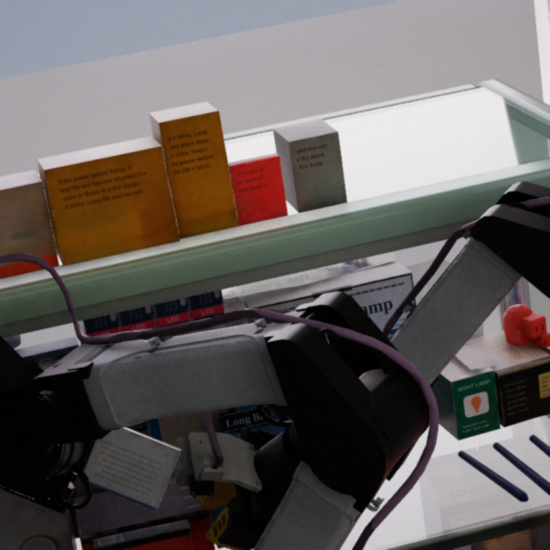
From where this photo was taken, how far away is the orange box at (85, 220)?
Roughly 153 centimetres
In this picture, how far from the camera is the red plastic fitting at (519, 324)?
Roughly 196 centimetres
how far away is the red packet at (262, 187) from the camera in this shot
Roughly 157 centimetres
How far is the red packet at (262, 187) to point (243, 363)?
Roughly 37 centimetres
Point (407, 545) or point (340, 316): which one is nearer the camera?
Point (340, 316)
